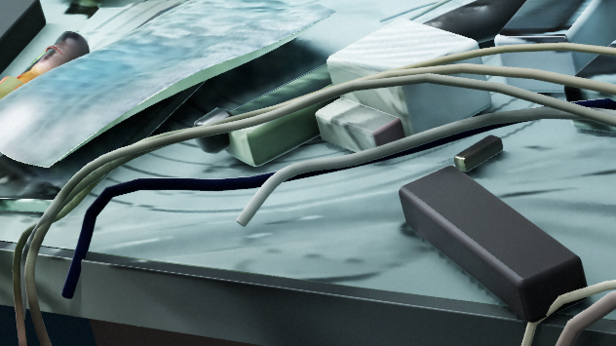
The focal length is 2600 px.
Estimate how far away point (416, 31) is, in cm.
116.3
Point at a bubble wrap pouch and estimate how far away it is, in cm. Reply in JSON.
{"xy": [112, 71], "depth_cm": 122.4}
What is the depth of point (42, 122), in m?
1.204
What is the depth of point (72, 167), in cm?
119.3
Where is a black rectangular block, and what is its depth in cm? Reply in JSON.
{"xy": [448, 222], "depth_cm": 102.4}
